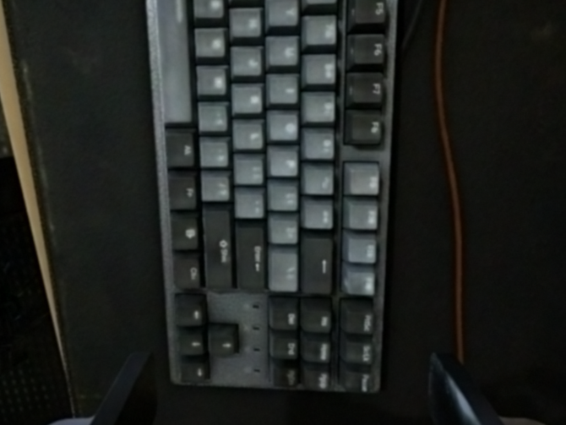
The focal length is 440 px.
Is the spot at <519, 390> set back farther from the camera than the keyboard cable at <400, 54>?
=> Yes
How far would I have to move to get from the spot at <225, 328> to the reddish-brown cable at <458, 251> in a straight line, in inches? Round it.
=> About 6 inches
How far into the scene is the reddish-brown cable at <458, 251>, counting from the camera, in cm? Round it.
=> About 28 centimeters
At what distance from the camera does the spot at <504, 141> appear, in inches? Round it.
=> About 10 inches
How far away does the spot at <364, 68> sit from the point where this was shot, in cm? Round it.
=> About 23 centimeters
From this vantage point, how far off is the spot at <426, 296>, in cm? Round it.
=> About 29 centimeters
